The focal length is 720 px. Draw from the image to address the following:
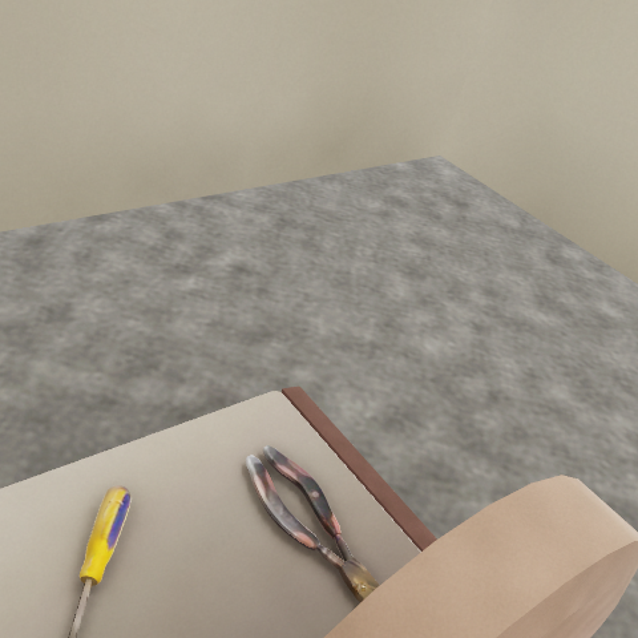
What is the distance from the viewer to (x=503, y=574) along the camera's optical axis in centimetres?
18.5

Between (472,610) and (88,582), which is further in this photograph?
(88,582)

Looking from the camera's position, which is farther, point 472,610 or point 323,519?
point 323,519

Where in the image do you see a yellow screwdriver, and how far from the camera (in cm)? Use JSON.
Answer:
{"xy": [104, 541], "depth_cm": 44.9}

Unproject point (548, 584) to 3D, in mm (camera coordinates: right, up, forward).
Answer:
(56, -67, 184)

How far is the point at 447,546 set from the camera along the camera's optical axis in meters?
0.19

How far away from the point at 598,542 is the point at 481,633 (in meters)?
0.05

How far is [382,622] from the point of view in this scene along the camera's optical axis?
18.1 centimetres

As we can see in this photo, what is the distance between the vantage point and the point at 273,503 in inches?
20.11

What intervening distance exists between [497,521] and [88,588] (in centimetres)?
32.1

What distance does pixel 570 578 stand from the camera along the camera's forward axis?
7.33 inches

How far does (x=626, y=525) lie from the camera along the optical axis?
8.87 inches

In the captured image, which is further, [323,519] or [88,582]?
[323,519]

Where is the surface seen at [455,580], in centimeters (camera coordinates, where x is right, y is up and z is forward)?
(3.4, -6.6, 18.3)

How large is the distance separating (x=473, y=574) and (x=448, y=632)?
1.6 cm

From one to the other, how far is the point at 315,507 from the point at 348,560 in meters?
0.05

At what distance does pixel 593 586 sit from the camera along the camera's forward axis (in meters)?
0.20

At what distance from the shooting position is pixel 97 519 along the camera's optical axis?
0.46 meters
